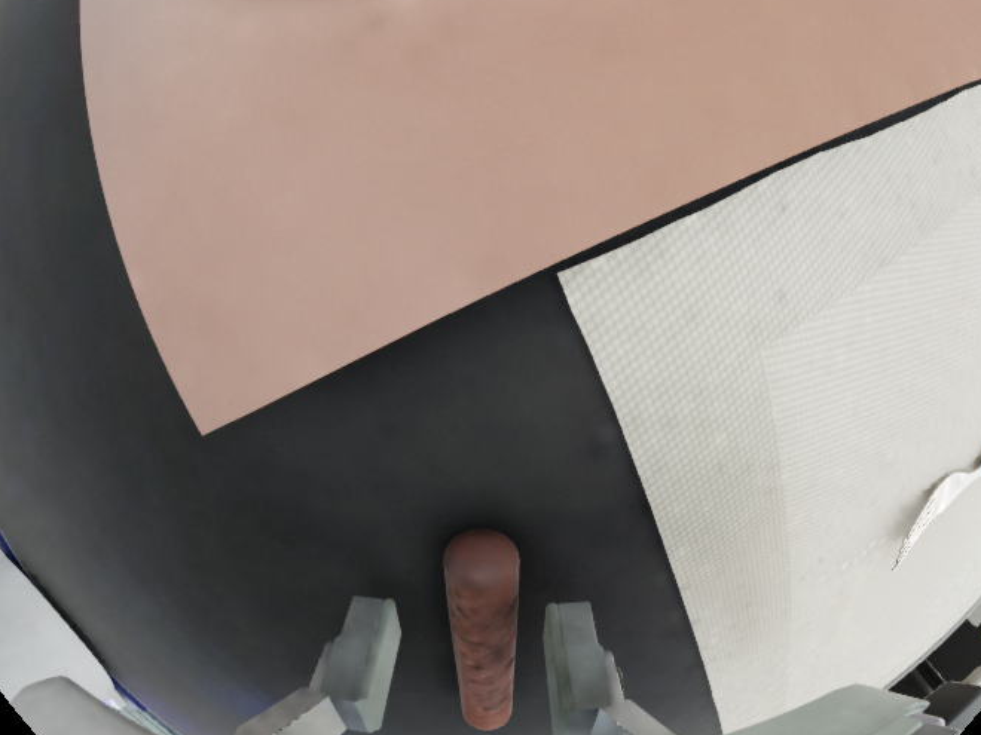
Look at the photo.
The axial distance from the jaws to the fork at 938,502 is 0.4 in.
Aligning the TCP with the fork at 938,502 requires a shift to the right.
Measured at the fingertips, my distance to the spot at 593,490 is 2.0 in.
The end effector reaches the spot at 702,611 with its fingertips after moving 3.2 in to the right, 0.8 in down and 0.5 in forward.
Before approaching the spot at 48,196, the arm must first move 6.3 in to the left and 5.2 in up.
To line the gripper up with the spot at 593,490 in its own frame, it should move 1.3 in to the right and 1.5 in up.
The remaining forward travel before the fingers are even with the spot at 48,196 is 0.5 in.
